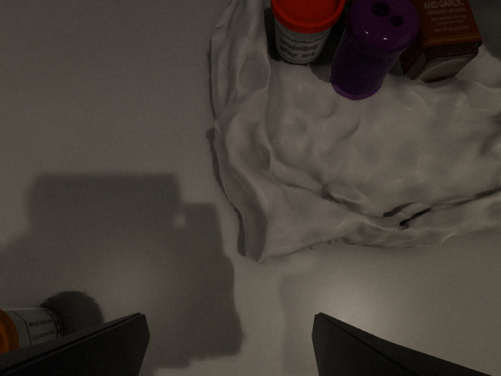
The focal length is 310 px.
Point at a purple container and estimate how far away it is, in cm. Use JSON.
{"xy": [365, 74], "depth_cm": 22.0}
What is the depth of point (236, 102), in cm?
20.7
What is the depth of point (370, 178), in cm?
23.1
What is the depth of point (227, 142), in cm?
19.4
